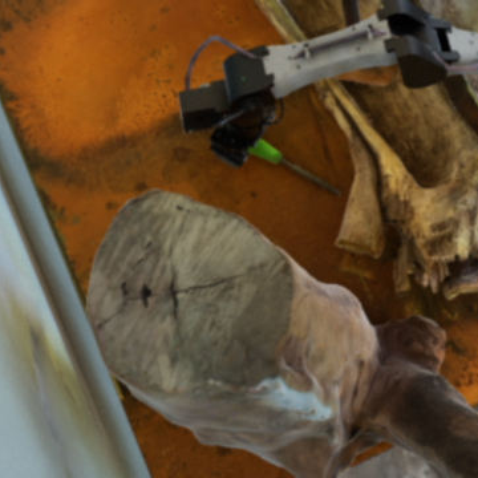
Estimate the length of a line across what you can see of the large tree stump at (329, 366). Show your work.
Physical size ≈ 24.6 cm
Opposite edges: (276, 465), (361, 308)
Apparent size = √((361 - 276)² + (465 - 308)²) = 179 px
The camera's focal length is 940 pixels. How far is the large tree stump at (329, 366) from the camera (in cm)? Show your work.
Depth = focal length · physical size / apparent size = 940 · 24.6 / 179 = 129.2 cm
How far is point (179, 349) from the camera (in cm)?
113.7
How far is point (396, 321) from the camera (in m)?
1.408
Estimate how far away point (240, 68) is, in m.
1.323
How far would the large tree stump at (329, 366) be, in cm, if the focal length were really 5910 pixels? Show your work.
Depth = focal length · physical size / apparent size = 5910 · 24.6 / 179 = 812.2 cm
